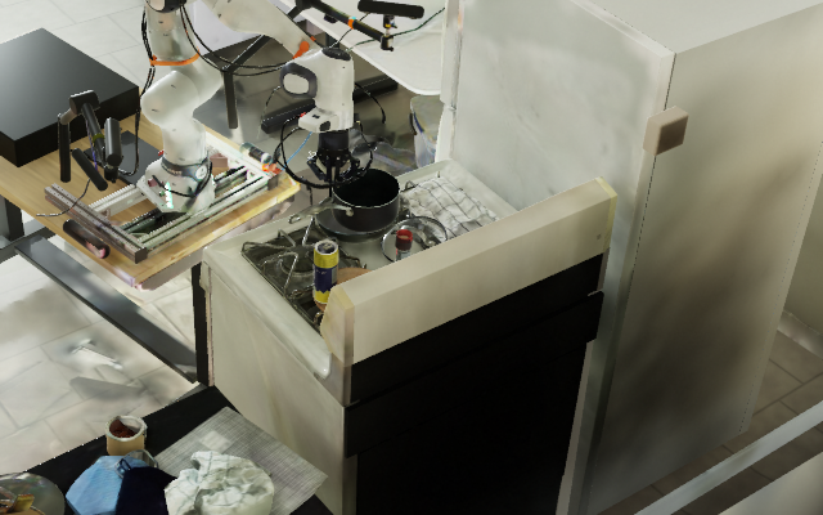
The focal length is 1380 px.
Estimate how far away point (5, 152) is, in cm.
389.7
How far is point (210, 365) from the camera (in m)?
3.611
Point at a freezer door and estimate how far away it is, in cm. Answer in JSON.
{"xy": [454, 53], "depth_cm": 360.0}
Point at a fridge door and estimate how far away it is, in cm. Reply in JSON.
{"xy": [448, 126], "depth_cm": 374.9}
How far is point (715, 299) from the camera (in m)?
3.678
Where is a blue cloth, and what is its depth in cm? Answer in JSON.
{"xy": [93, 480], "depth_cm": 293.8}
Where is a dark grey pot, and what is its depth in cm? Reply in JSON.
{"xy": [358, 206], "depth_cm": 325.4}
